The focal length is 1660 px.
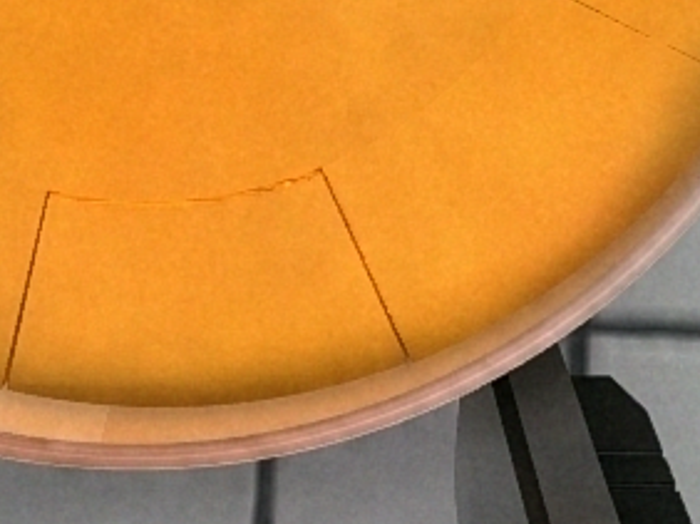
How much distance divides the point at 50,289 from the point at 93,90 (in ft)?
0.06

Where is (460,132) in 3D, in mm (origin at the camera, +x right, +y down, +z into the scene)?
(9, -11, 137)

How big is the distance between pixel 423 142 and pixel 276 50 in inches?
0.59

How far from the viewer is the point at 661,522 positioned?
13.0cm

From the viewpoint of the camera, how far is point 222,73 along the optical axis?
5.54 inches

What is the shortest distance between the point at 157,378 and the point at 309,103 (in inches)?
1.04

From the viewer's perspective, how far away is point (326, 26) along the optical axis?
0.461 ft

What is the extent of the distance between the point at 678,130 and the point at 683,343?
0.08 m

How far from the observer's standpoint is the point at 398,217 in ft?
0.45

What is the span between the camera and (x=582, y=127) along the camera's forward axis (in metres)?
0.14

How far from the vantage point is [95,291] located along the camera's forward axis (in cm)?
13.9

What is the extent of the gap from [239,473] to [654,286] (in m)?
0.06

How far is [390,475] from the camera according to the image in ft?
0.68

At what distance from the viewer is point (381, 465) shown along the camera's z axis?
0.682ft

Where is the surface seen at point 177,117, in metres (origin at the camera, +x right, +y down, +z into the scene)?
(-0.015, -0.012, 0.141)

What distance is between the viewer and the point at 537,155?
0.447 ft

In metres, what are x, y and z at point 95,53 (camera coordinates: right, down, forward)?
(-0.022, -0.018, 0.141)
